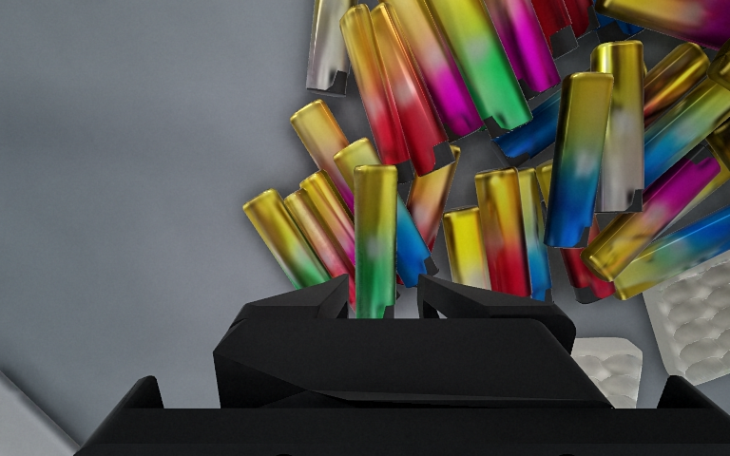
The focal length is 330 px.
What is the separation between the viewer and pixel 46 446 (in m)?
0.200

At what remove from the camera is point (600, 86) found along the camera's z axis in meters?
0.146

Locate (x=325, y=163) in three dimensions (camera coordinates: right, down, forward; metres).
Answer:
(-0.021, -0.034, 0.171)

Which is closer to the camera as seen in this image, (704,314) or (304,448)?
(304,448)

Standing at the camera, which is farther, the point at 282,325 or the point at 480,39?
the point at 480,39

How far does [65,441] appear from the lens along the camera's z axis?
0.685 feet

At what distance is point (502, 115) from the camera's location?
0.155 m

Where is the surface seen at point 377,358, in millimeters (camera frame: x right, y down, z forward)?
(2, 25, 64)

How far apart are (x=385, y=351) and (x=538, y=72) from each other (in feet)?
0.497

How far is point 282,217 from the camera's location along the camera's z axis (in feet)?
0.580

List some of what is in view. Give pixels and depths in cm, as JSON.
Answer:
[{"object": "green-gold lighter", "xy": [459, 16], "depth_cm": 14.7}, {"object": "red-gold lighter", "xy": [504, 258], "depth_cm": 17.6}, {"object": "yellow lighter", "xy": [460, 229], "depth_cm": 17.9}, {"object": "blue-gold lighter", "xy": [577, 181], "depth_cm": 15.4}]

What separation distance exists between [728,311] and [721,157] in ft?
0.320

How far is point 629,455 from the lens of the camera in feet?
0.152

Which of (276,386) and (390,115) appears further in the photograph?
(390,115)

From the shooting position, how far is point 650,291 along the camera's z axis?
0.631ft

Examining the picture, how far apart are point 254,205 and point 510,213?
0.134m

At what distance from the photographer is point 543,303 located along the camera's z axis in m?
0.078
